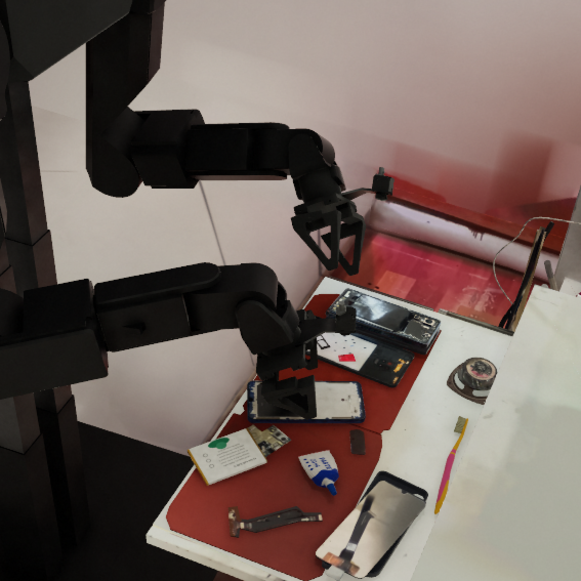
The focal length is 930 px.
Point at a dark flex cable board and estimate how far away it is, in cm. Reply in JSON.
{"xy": [237, 525], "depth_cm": 113.4}
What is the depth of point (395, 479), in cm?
121.9
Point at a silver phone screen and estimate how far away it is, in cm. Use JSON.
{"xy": [377, 513], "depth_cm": 116.5}
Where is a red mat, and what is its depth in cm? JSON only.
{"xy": [211, 528], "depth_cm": 113.0}
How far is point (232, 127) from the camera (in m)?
1.366
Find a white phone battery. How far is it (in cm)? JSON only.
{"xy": [221, 462], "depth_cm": 120.1}
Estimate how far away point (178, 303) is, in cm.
111.5
